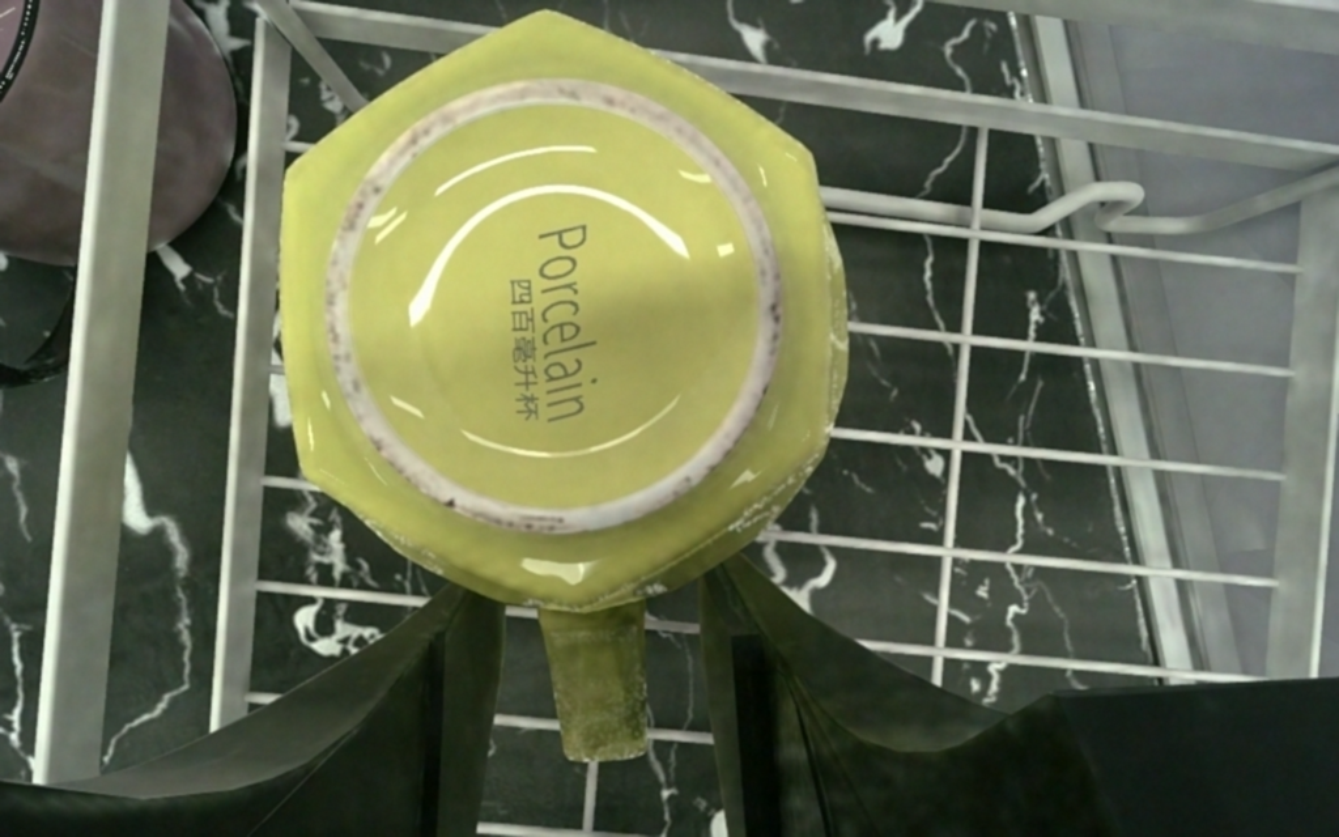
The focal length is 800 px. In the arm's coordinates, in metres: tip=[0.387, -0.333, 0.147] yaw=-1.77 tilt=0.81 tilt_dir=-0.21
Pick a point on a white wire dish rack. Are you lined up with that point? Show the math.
White wire dish rack: at (1310, 510)
Where the gripper would land if lowered vertically: (616, 501)
Gap right in the picture ≈ 0.169 m
Gap up in the picture ≈ -0.007 m
Picture right, in the arm's axes = (cos(yaw), sin(yaw)) = (cos(-1.77), sin(-1.77)) = (-0.198, -0.980)
Picture up, in the arm's axes = (-sin(yaw), cos(yaw)) = (0.980, -0.198)
Move = gap right × picture right + gap up × picture up = 0.169 × (-0.198, -0.980) + (-0.007) × (0.980, -0.198) = (-0.040, -0.164) m
New position = tip + move = (0.387, -0.333) + (-0.040, -0.164) = (0.347, -0.497) m
Distance to move = √((-0.040)² + (-0.164)²) = 0.169 m
Lined up (within 0.02 m)? 0.169 ≥ 0.02, so no
